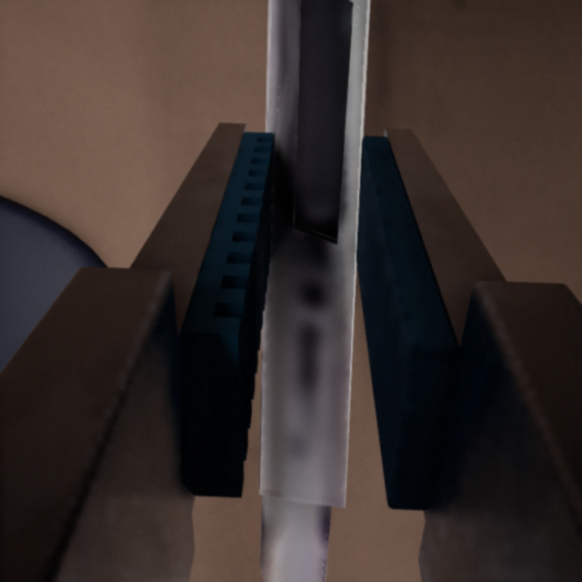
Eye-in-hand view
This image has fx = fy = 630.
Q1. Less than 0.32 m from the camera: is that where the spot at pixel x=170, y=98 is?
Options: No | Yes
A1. Yes

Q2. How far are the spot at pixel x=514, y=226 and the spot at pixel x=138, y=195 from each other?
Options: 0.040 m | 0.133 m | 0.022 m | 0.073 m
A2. 0.133 m

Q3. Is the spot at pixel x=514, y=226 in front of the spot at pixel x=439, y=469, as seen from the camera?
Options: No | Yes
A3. No

